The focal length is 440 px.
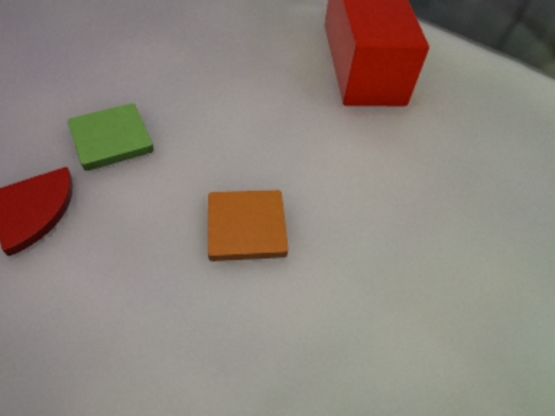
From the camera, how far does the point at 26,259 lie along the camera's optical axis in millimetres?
136

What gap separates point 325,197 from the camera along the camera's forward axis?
157 mm

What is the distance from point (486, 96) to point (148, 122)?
0.148 metres

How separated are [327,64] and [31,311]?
0.504ft

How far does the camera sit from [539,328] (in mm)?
131

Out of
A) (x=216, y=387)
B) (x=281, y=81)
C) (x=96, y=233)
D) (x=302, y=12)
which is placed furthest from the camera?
(x=302, y=12)

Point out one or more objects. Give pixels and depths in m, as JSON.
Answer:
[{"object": "red quarter circle tile", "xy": [39, 207], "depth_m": 0.142}, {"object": "green square tile", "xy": [97, 148], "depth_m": 0.159}, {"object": "red block", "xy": [382, 33], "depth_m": 0.167}, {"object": "orange square tile", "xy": [233, 237], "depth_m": 0.139}]

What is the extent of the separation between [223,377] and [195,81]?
12.5 cm

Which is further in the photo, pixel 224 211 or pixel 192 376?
pixel 224 211

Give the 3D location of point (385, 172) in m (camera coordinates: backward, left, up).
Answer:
(-0.166, -0.041, 0.013)

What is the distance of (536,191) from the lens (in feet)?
0.539

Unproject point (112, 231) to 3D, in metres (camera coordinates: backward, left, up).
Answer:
(-0.144, 0.053, -0.008)

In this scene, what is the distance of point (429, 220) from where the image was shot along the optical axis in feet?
0.503

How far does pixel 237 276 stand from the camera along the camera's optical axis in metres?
0.136

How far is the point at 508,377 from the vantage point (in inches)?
4.80

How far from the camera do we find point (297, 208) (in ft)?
0.502

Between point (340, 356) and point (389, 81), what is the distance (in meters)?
0.110

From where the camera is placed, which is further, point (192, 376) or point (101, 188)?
point (101, 188)
